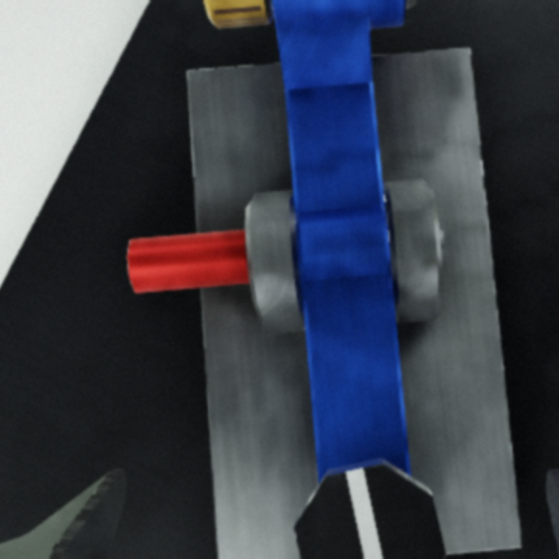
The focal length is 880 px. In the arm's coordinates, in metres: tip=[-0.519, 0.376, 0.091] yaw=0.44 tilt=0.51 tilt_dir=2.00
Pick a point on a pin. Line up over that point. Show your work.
Pin: at (179, 260)
Going straight down, the gripper lands at: (338, 456)
Offset right in the image ≈ -0.032 m
Offset up in the image ≈ 0.039 m
Image right, in the arm's axes = (cos(yaw), sin(yaw)) = (cos(0.44), sin(0.44)) = (0.905, 0.426)
Image up, in the arm's axes = (-sin(yaw), cos(yaw)) = (-0.426, 0.905)
Move = offset right · image right + offset up · image up = -0.032 · (0.905, 0.426) + 0.039 · (-0.426, 0.905) = (-0.046, 0.022) m
Target = tip + move = (-0.519, 0.376) + (-0.046, 0.022) = (-0.565, 0.398) m
Length of the move = √((-0.046)² + 0.022²) = 0.051 m
Already lined up (within 0.02 m)? 0.051 ≥ 0.02, so no
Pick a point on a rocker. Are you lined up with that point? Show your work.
Rocker: at (351, 305)
Going straight down, the gripper lands at: (338, 456)
Offset right in the image ≈ 0.003 m
Offset up in the image ≈ 0.030 m
Image right, in the arm's axes = (cos(yaw), sin(yaw)) = (cos(0.44), sin(0.44)) = (0.905, 0.426)
Image up, in the arm's axes = (-sin(yaw), cos(yaw)) = (-0.426, 0.905)
Move = offset right · image right + offset up · image up = 0.003 · (0.905, 0.426) + 0.030 · (-0.426, 0.905) = (-0.010, 0.028) m
Target = tip + move = (-0.519, 0.376) + (-0.010, 0.028) = (-0.529, 0.404) m
Length of the move = √((-0.010)² + 0.028²) = 0.030 m
Lined up (within 0.02 m)? 0.030 ≥ 0.02, so no
